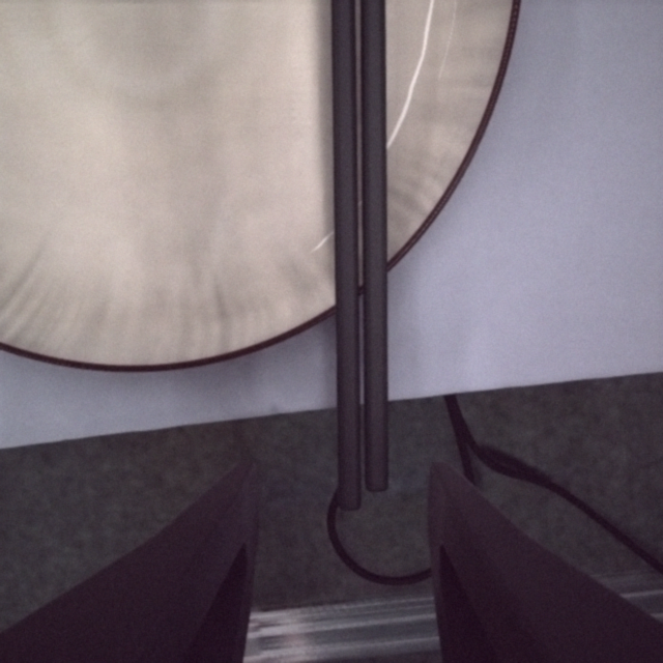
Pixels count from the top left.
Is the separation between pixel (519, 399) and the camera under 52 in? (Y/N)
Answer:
Y
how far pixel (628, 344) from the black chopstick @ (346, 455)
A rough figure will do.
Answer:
about 4 in
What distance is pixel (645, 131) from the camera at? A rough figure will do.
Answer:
about 7 in
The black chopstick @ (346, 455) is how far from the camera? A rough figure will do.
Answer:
about 6 in
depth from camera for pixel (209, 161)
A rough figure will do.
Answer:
about 6 in
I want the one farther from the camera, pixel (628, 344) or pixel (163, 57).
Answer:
pixel (628, 344)
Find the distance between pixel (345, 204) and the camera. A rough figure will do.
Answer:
about 6 in
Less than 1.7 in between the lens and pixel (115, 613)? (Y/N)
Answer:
N
